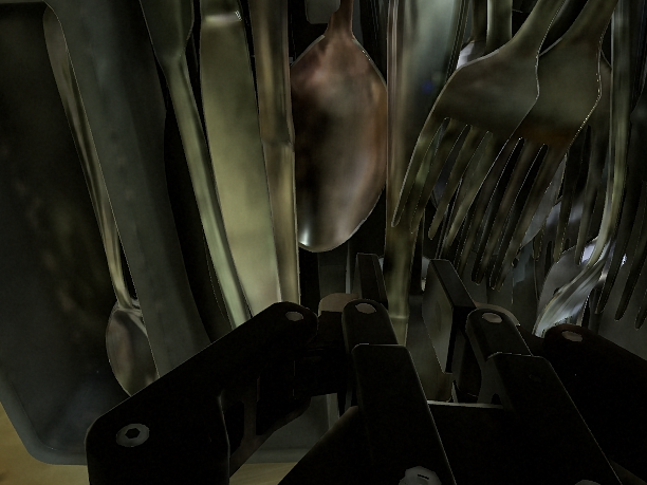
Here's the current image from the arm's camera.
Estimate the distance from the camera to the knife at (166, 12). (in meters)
0.140 m.

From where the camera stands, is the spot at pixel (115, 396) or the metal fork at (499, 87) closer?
The metal fork at (499, 87).

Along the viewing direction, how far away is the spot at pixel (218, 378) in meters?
0.093 m.

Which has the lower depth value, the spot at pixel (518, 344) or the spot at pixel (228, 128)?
The spot at pixel (518, 344).

